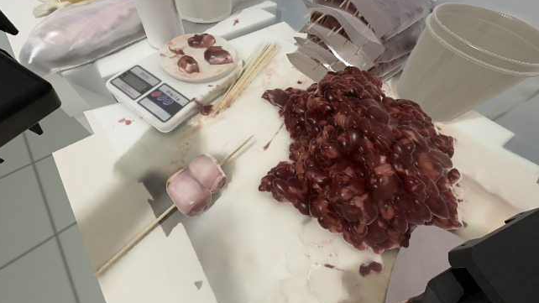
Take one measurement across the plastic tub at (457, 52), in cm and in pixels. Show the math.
Actual size ≈ 19.7 cm
Opposite edges: (459, 116), (505, 13)
Size in the image = √((505 - 459)² + (116 - 13)²) = 113 px
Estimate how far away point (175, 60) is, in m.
0.39
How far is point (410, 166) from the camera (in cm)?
25.0
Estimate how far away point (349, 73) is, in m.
0.37
